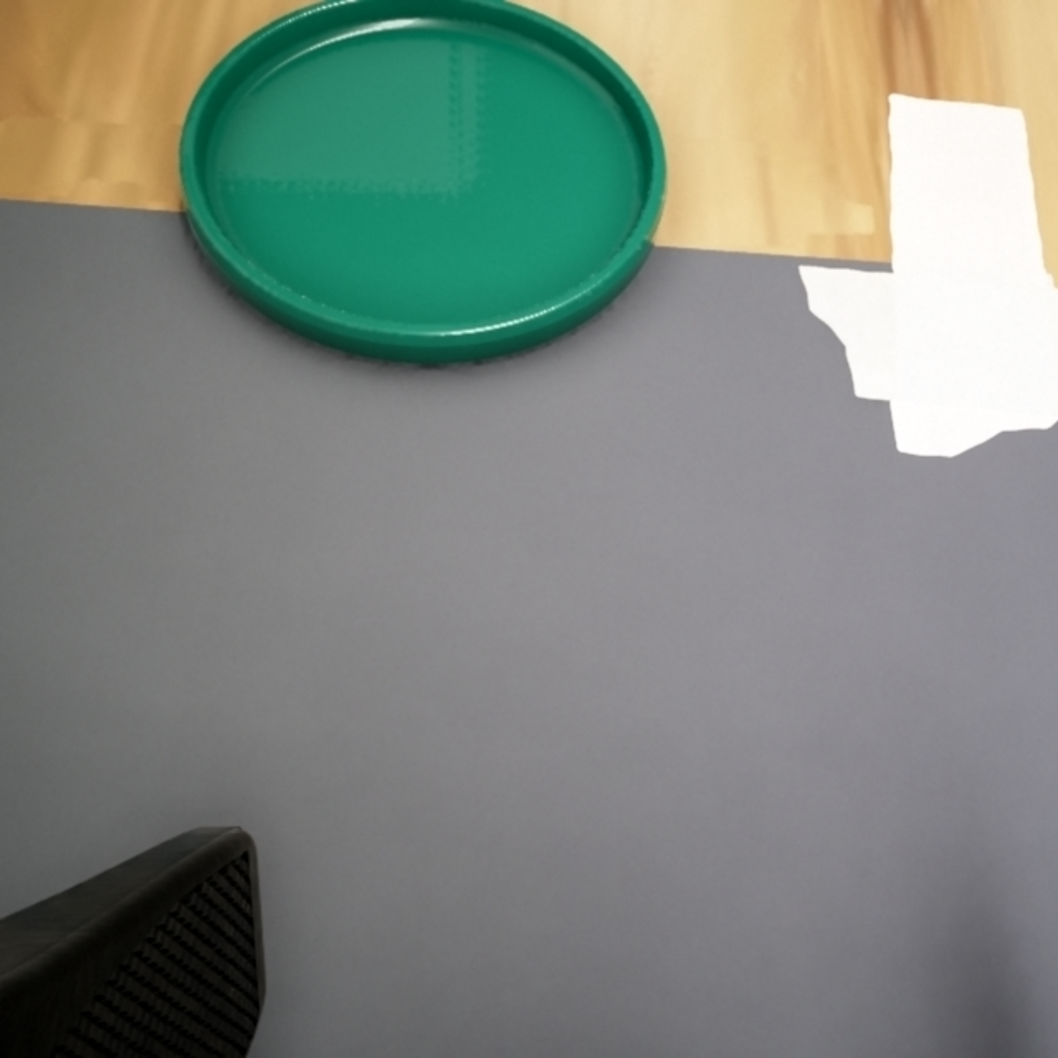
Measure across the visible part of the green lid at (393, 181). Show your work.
Real size ≈ 8.4 cm
Endpoints: (178, 181), (667, 181)
Size in the image = 667 - 178 = 489 px
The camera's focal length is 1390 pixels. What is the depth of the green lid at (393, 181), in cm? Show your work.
Depth = focal length * real size / size in the image = 1390 * 8.4 / 489 = 23.9 cm
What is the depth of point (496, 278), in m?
0.242
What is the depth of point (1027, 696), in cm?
21.7
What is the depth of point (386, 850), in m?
0.192
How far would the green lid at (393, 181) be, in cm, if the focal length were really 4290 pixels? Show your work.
Depth = focal length * real size / size in the image = 4290 * 8.4 / 489 = 73.7 cm
